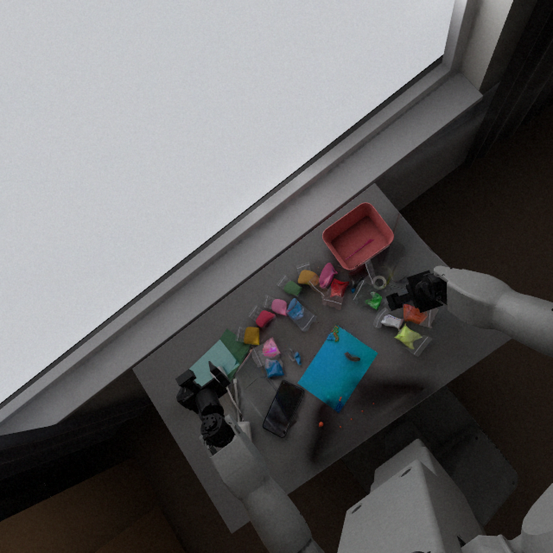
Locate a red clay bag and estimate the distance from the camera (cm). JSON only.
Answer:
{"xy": [332, 297], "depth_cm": 144.9}

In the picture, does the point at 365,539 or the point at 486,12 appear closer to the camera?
the point at 365,539

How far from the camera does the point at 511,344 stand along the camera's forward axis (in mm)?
2021

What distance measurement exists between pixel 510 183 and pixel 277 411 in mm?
1458

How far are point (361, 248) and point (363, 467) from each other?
3.039 feet

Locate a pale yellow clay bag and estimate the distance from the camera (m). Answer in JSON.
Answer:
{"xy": [409, 339], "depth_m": 1.378}

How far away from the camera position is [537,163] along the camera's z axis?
81.93 inches

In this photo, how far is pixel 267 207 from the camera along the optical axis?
4.951 feet

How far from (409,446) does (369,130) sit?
93.8 cm

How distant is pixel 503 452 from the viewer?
1.980 m

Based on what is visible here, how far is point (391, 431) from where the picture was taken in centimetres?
184.0

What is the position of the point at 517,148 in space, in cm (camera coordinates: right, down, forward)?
(105.9, -56.4, 210.8)

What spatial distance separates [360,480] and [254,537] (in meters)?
0.649

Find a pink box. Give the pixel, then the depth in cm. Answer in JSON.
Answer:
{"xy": [366, 229], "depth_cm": 145.8}

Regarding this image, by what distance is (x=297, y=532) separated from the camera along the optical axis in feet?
3.482

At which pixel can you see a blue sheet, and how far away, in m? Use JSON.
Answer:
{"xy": [341, 378], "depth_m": 1.424}

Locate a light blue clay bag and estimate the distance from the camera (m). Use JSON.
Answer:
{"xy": [305, 316], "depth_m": 1.460}

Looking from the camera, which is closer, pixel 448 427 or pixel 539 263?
pixel 448 427

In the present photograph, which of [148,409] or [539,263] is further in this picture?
[148,409]

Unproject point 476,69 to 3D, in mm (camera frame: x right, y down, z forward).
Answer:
(576, -596, 1379)

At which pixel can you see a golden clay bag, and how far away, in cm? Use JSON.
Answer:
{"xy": [251, 338], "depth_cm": 148.4}

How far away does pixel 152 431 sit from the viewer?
2.330 meters

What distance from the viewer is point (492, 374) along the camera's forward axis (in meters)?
2.024
